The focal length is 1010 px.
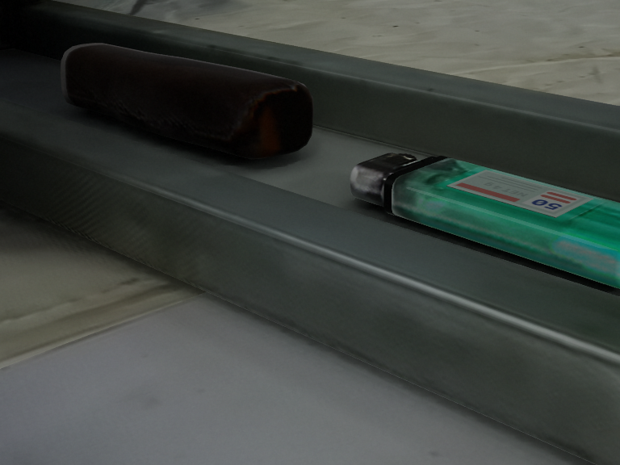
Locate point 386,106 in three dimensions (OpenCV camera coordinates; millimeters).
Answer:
(23, -38, 308)

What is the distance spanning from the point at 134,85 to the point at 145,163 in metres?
0.083

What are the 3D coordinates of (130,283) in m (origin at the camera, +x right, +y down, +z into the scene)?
(-0.041, 0.012, 0.228)

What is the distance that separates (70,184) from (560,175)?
12.9cm

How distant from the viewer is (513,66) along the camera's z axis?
0.416m

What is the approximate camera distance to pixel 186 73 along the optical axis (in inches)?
11.93

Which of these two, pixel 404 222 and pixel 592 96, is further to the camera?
pixel 592 96

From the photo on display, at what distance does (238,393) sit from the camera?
0.183 m

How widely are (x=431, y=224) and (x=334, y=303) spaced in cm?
6.2

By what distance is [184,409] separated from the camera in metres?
0.178

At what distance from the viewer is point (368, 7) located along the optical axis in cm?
54.8

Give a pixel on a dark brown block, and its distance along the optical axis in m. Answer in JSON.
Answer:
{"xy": [175, 88], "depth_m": 0.300}

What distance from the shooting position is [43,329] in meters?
0.208

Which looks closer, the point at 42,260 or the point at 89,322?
the point at 89,322

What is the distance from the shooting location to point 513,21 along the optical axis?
506 mm

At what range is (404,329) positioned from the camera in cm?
17.8

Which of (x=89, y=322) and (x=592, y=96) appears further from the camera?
(x=592, y=96)

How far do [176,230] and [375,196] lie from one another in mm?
60

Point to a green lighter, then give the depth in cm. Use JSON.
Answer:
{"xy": [449, 203], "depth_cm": 23.8}
